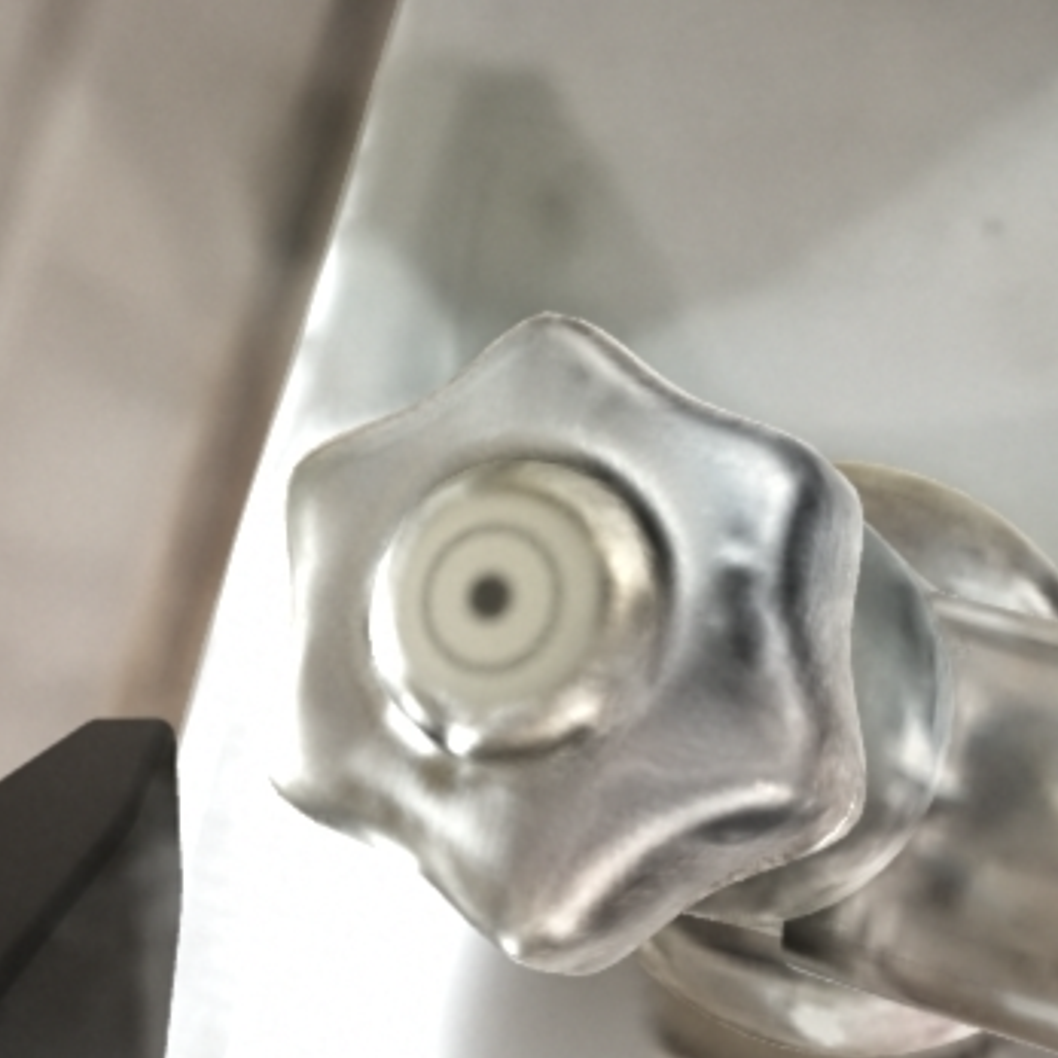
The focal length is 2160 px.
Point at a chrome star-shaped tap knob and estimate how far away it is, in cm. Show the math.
Pixel: (635, 721)
Edge pixels: (302, 454), (847, 830)
Size in pixels = √((847 − 302)² + (830 − 454)²) = 662 px
Real size ≈ 3.6 cm
Distance from the camera = focal length × real size ÷ size in pixels = 2160 × 3.6 ÷ 662 = 11.7 cm
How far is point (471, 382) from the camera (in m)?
0.121
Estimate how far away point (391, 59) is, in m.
0.213
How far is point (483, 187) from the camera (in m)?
0.203
